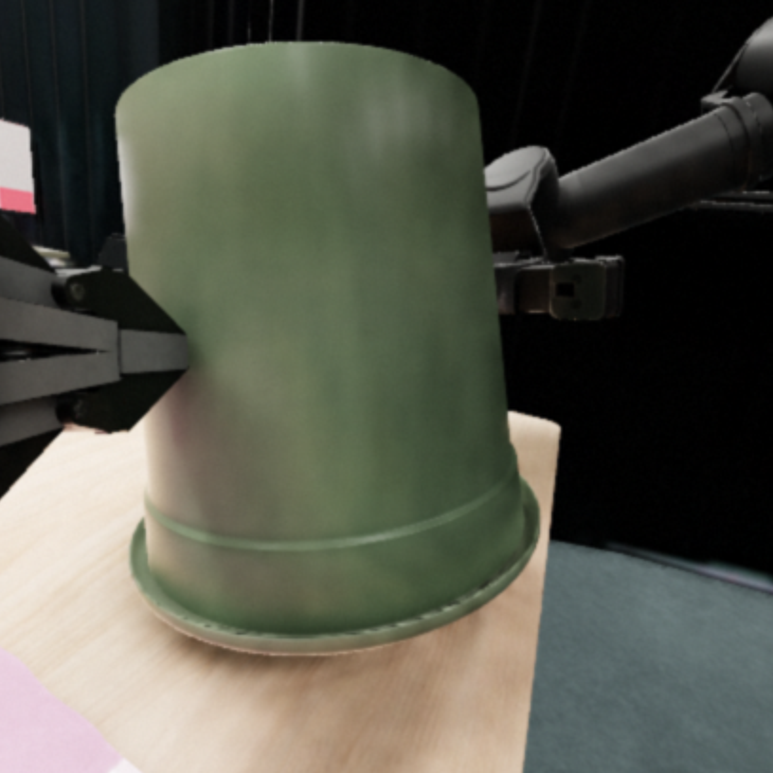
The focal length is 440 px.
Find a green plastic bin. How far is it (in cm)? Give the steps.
Location: (381, 300)
Endpoints: (320, 41), (336, 653)
Apparent span = sqrt((336 - 320)**2 + (653 - 41)**2) = 612 px
Real span ~ 19.9 cm
Distance = focal length * real span / apparent span = 440 * 19.9 / 612 = 14.3 cm
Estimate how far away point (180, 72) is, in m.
0.142
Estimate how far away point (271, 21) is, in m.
1.459
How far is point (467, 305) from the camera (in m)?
0.171
